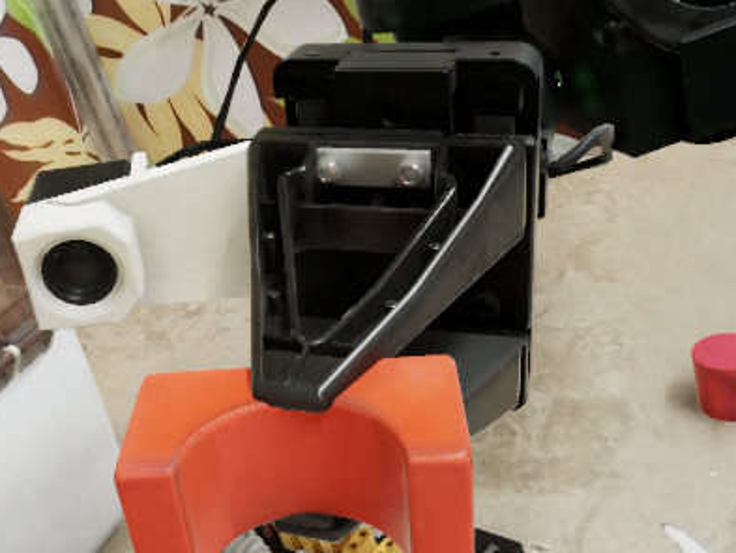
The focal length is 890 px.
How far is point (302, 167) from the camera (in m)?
0.205
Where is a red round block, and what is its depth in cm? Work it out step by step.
Pixel: (721, 385)
Endpoints: (724, 333), (735, 421)
Apparent size = √((735 - 724)² + (421 - 333)²) = 89 px
Physical size ≈ 4.1 cm
Depth = focal length × physical size / apparent size = 890 × 4.1 / 89 = 41.0 cm
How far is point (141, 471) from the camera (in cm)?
15.0
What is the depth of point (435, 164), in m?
0.202
